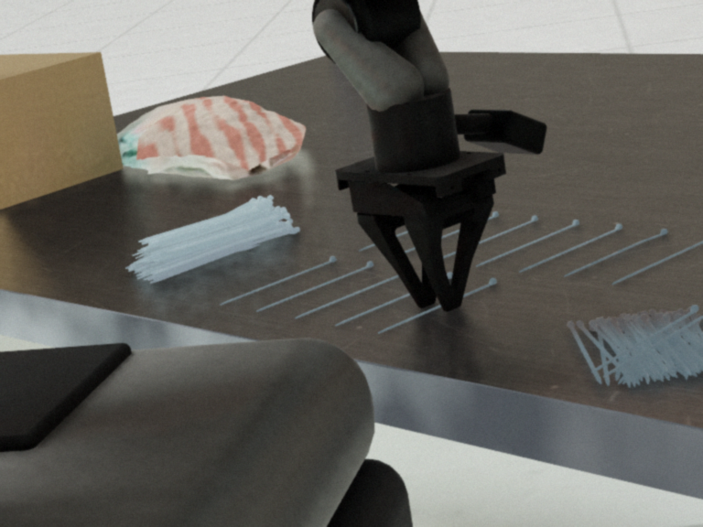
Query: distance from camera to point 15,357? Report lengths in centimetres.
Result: approximately 103.6 centimeters
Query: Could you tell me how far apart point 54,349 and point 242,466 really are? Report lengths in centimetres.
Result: approximately 23.4 centimeters
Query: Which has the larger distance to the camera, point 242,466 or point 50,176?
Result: point 50,176
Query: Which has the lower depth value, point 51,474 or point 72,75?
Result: point 51,474
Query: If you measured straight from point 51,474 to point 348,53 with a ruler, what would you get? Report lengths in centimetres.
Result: approximately 39.4 centimeters
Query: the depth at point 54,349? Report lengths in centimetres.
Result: approximately 104.0 centimeters
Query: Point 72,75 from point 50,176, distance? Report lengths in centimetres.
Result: approximately 10.5 centimeters
